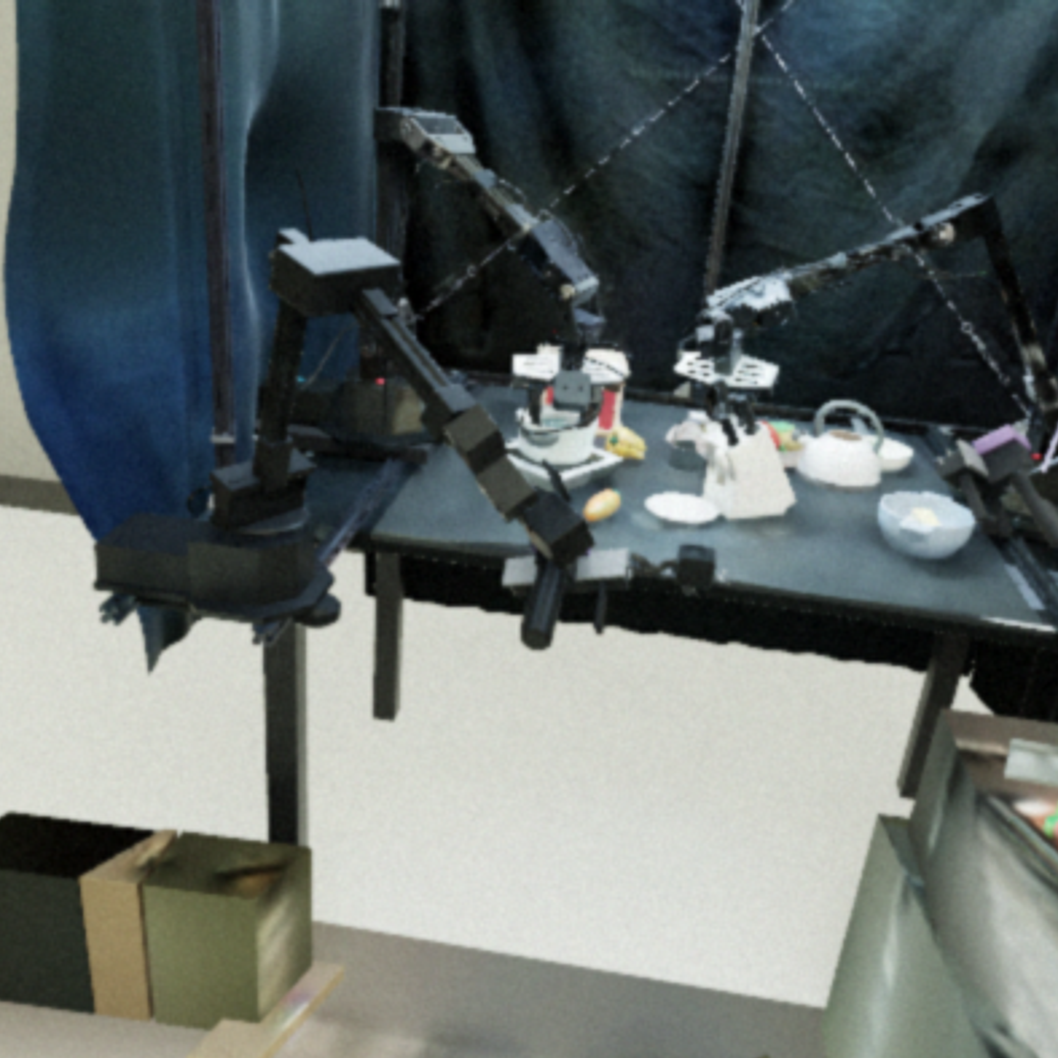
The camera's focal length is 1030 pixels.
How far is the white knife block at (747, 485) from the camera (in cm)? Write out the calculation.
Physical size ≈ 12.6 cm
Endpoints: (741, 427), (751, 517)
Size in the image = sqrt((751 - 741)^2 + (517 - 427)^2) = 91 px
Distance from the camera = focal length * physical size / size in the image = 1030 * 12.6 / 91 = 142.6 cm
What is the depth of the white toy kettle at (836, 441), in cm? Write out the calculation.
Physical size ≈ 13.8 cm
Endpoints: (836, 400), (836, 491)
Size in the image = 491 - 400 = 91 px
Distance from the camera = focal length * physical size / size in the image = 1030 * 13.8 / 91 = 156.2 cm
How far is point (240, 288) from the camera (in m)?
1.283
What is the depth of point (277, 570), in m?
1.026
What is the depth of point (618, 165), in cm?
178.0
